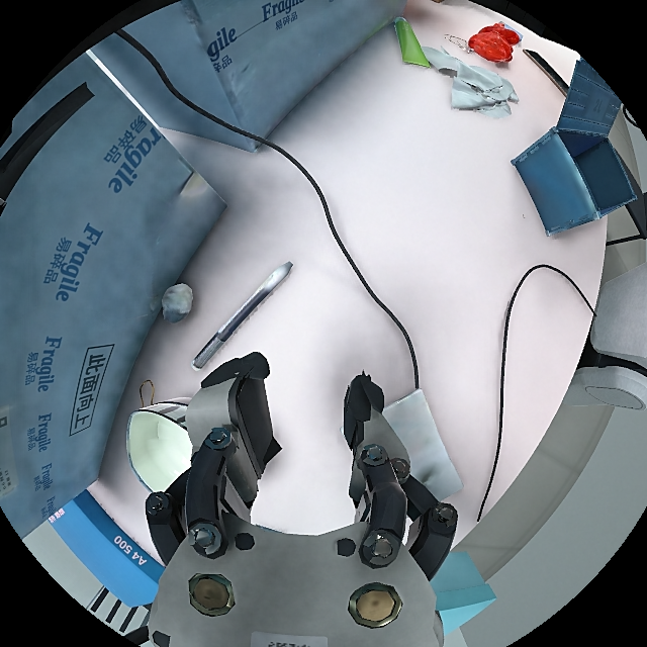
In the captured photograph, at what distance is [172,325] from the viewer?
232 millimetres

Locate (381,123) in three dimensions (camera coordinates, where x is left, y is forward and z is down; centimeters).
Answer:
(-6.6, 22.3, -22.5)

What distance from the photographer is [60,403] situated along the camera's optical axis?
0.13 metres

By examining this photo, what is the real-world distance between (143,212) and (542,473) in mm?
2067

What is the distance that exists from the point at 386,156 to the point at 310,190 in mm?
92

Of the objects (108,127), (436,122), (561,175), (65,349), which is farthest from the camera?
(436,122)

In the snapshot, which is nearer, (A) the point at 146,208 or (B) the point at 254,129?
(A) the point at 146,208

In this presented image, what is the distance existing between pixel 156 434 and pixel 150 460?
2.9 centimetres

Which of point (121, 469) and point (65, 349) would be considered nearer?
point (65, 349)

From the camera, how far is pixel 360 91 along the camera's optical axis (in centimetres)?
22.0

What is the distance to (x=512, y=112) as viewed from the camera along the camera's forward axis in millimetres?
218

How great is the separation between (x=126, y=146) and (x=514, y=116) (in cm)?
47.1

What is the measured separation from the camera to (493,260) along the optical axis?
22.9cm

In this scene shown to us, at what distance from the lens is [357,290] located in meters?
0.23

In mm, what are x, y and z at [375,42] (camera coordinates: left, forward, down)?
(-80, 214, -429)

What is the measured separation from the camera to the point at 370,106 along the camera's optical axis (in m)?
0.22

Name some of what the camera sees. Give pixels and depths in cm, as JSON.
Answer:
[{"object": "pen", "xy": [265, 286], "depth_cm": 22.4}, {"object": "light grey cloth", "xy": [487, 90], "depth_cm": 20.7}, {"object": "dark cable", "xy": [169, 83], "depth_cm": 8.4}, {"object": "dark blue box", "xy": [582, 193], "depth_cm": 14.4}, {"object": "green tube", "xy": [420, 59], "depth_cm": 20.9}]

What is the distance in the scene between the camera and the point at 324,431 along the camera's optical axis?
9.30 inches
